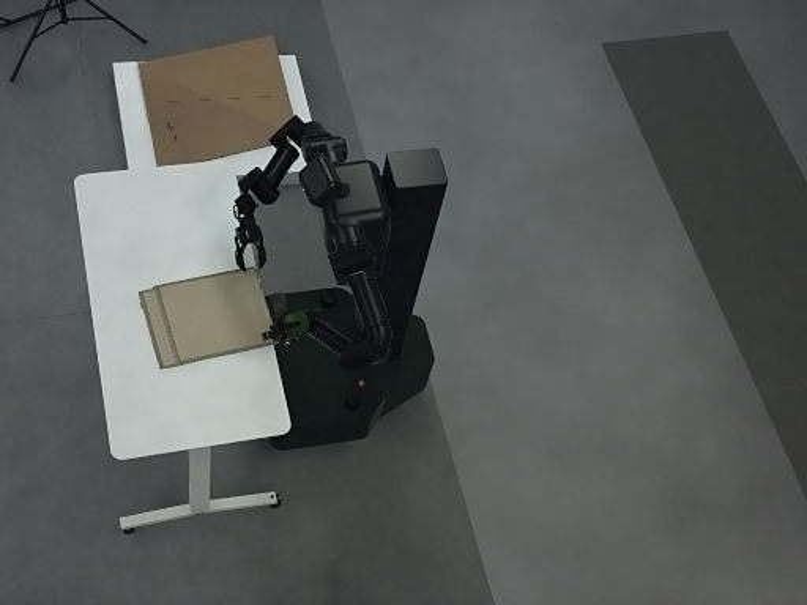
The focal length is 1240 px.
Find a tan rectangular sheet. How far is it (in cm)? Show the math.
Pixel: (210, 315)
Edges: (148, 330), (266, 303)
Size in pixels = sqrt((266 - 148)**2 + (330 - 303)**2) = 121 px
True size ~ 42.3 cm
Depth = focal length * true size / size in pixels = 1240 * 42.3 / 121 = 433.5 cm
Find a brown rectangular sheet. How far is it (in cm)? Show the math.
Pixel: (194, 114)
Edges: (148, 117), (286, 88)
Size in pixels = sqrt((286 - 148)**2 + (117 - 88)**2) = 141 px
True size ~ 67.0 cm
Depth = focal length * true size / size in pixels = 1240 * 67.0 / 141 = 589.2 cm
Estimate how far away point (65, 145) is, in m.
5.679
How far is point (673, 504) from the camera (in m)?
5.090
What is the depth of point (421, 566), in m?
4.808
